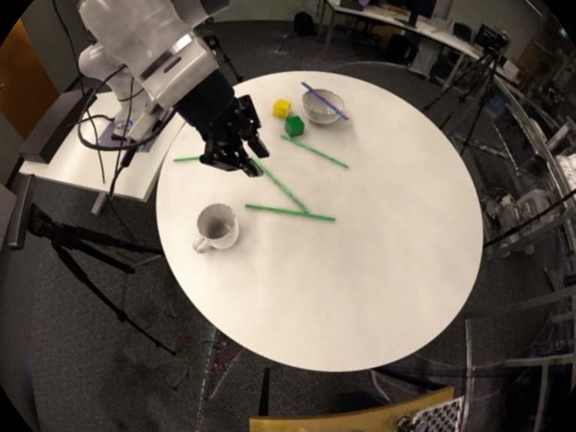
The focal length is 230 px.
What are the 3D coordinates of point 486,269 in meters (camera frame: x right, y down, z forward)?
(1.617, 0.437, 1.347)

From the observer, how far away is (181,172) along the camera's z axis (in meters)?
0.66

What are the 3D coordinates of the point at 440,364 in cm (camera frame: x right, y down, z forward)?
(100.0, 97.5, 104.8)

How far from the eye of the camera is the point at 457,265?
58.5cm

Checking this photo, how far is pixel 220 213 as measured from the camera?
552 mm

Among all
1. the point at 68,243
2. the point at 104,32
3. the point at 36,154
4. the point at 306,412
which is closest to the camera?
the point at 104,32

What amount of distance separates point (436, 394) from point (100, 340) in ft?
5.71

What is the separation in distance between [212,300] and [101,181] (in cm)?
60.1

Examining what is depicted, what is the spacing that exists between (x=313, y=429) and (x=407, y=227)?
616mm

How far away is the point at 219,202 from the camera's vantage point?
62.6 centimetres

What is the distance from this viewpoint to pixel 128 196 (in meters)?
0.62

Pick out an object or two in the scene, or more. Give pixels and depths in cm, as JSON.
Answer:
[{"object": "white mug", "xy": [222, 220], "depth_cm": 58.2}, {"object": "yellow cube", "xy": [282, 110], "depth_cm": 75.2}, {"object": "green cube", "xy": [295, 124], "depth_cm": 71.0}]

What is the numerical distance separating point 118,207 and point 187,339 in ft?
3.50

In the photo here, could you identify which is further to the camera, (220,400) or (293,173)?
(220,400)

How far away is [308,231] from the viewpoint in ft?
1.99

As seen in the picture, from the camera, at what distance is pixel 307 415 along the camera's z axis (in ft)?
3.04

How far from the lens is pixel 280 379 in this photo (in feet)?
3.34

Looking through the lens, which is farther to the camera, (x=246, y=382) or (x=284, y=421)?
(x=246, y=382)
